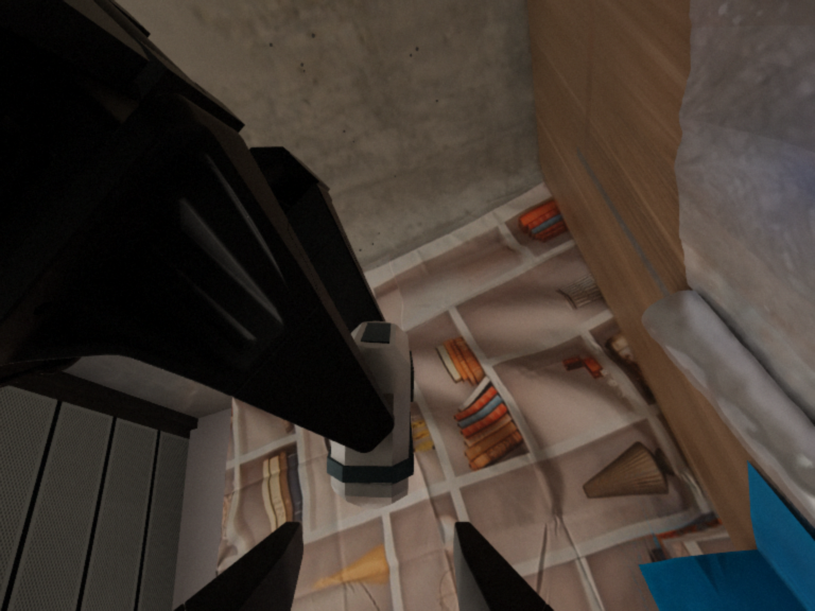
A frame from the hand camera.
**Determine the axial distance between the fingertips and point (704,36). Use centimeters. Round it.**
Roughly 23 cm ahead of the tips.

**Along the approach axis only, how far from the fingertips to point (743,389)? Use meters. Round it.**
Roughly 0.25 m.

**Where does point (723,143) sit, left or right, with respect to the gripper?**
I'd say right.

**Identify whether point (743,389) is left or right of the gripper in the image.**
I'm going with right.

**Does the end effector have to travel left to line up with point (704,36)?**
no

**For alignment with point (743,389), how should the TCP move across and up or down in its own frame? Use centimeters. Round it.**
It's 30 cm to the right and 9 cm down.

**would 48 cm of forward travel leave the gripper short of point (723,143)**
no

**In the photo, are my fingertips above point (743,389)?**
No.

